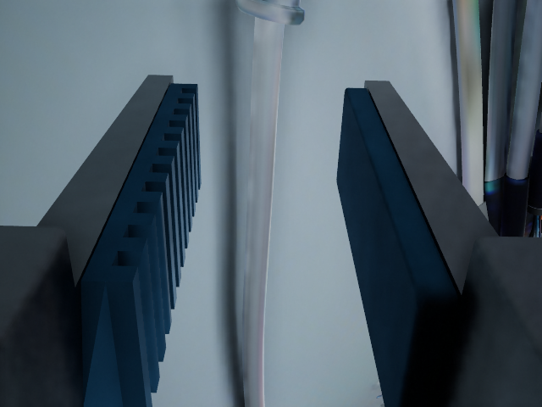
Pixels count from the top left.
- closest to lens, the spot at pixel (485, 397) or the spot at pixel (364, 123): The spot at pixel (485, 397).
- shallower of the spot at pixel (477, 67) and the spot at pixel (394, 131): The spot at pixel (394, 131).
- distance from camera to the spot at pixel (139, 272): 0.048 meters.
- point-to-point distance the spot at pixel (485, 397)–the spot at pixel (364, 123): 0.041 meters.
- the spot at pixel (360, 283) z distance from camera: 0.068 meters.
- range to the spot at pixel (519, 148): 0.194 meters.
